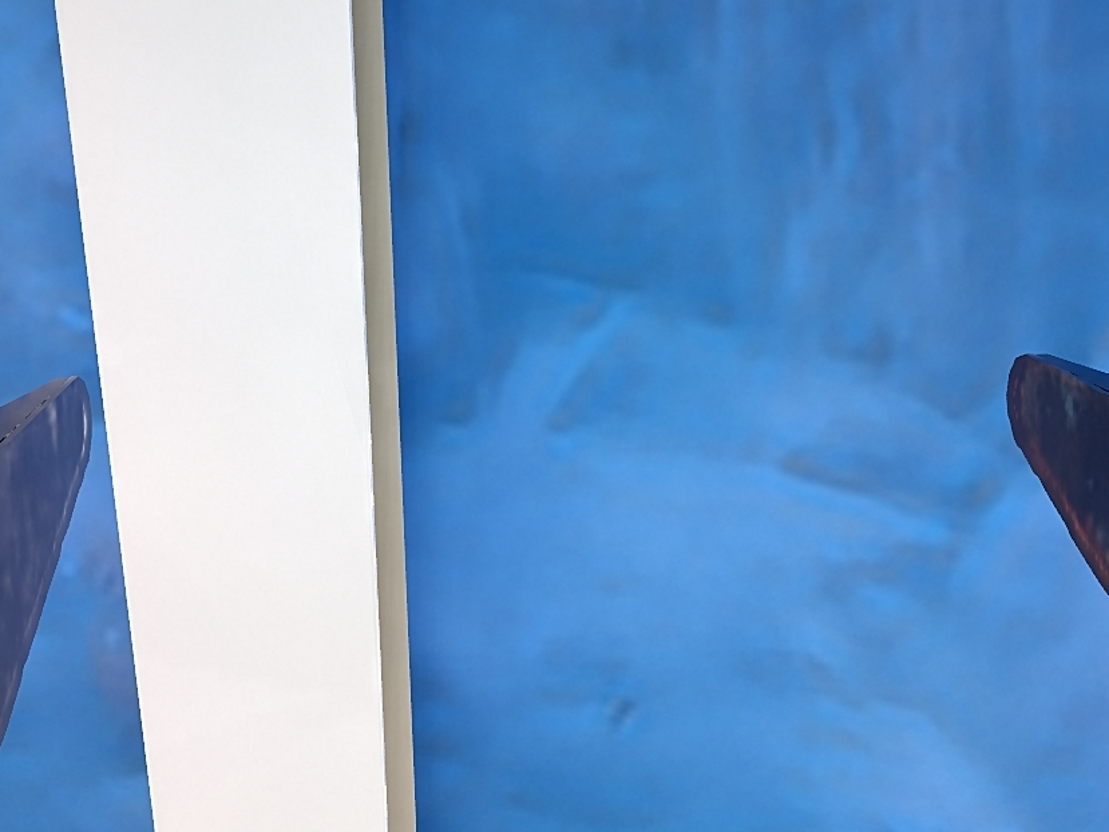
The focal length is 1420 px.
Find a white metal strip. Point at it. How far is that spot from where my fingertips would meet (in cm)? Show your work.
Where the fingertips would meet: at (543, 367), depth ≈ 13.4 cm
White metal strip: at (278, 582), depth ≈ 26.1 cm
Ahead = object depth − fingertip depth = 26.1 − 13.4 = 12.7 cm
Right of the fingertips ≈ -3.8 cm
Down from the fingertips ≈ 4.4 cm
Distance = √(ahead² + right² + down²) = √(12.7² + (-3.8)² + 4.4²) = 14.0 cm
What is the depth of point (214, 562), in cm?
25.8
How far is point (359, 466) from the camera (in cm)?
25.3
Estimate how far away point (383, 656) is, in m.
0.295
